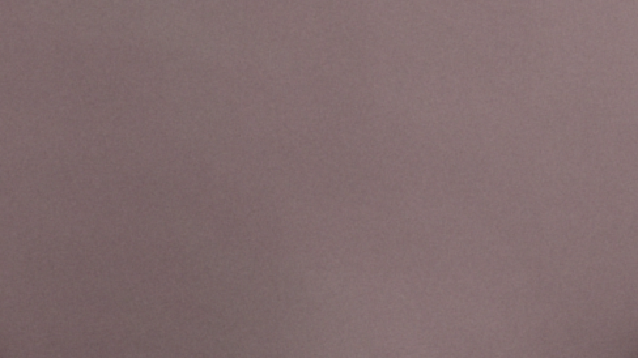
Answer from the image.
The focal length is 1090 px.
Looking at this photo, what's the depth of the point at column 211, row 45? In millimeters, please. Leave out the unit. Answer: 112
I'd like to know the distance between the point at column 130, row 177 and the point at column 211, row 45. In millimeters, please. Leave out the unit. Answer: 16
Let me know the depth of the point at column 289, row 175. In millimeters, please. Leave out the unit. Answer: 114
Say the depth of the point at column 613, row 56. In millimeters, please. Leave out the unit. Answer: 114
how far away is the point at column 613, row 56 from the point at column 437, row 64
In millimeters, please. Leave out the unit. Answer: 18
How much is the distance from the point at column 569, row 213 to the point at column 289, row 175? In millimeters, please. Leave out the unit. Answer: 30
camera to the point at column 569, row 213 distance pls
In millimeters, please. Leave out the unit. Answer: 115
So how far away from us is the point at column 437, row 64 in this picture? In millimeters, please. Leave out the unit. Answer: 113
